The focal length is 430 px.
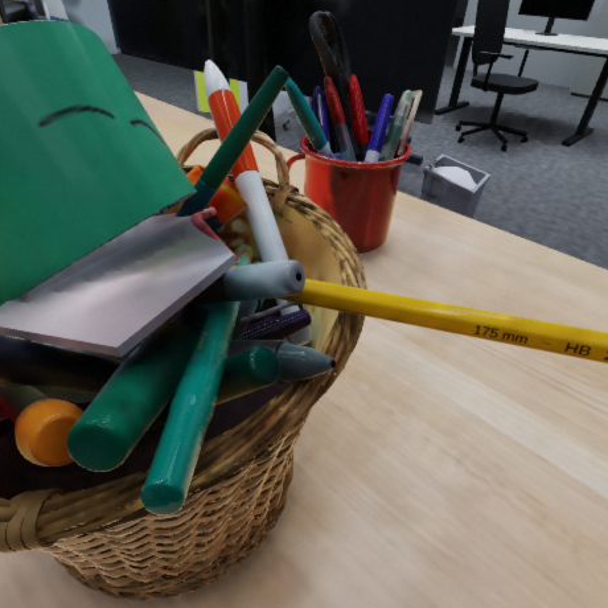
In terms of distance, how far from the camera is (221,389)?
0.097m

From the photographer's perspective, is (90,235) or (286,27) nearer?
(90,235)

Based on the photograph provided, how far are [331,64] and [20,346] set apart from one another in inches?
13.69

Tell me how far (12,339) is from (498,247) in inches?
16.01

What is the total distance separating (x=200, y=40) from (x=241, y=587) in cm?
189.6

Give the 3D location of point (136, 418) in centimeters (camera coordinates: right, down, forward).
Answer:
(-2.7, 1.8, 6.7)

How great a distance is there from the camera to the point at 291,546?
18.5cm

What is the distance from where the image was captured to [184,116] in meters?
0.697

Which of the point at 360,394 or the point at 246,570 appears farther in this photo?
the point at 360,394

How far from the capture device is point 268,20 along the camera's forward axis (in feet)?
4.764

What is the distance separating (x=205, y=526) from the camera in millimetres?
132

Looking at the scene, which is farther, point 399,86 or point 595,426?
point 399,86

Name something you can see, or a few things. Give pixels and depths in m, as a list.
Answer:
- yellow pencil (315,291): 0.120 m
- green pen (193,387): 0.076 m
- black scissors (339,64): 0.374 m

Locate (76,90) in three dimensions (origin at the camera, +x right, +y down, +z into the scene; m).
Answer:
(-0.054, -0.050, 0.104)

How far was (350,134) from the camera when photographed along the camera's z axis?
38.1 centimetres

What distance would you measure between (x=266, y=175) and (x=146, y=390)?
18.87 inches

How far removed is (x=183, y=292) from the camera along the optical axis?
84mm

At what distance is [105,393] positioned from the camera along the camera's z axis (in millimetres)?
69
